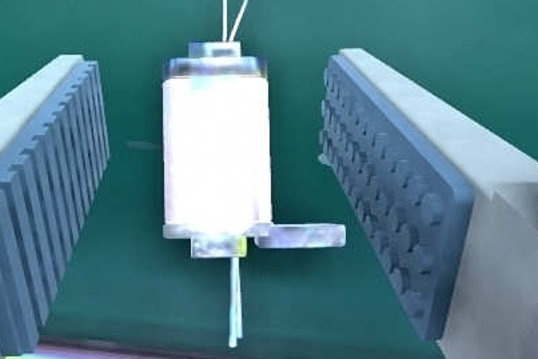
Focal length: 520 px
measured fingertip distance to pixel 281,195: 4 centimetres
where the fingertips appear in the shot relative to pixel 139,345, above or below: above
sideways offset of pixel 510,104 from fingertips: right 8 centimetres
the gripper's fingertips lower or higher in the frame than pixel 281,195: higher
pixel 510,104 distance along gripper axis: 3 centimetres
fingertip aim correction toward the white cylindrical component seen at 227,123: right 0 centimetres, down 1 centimetre
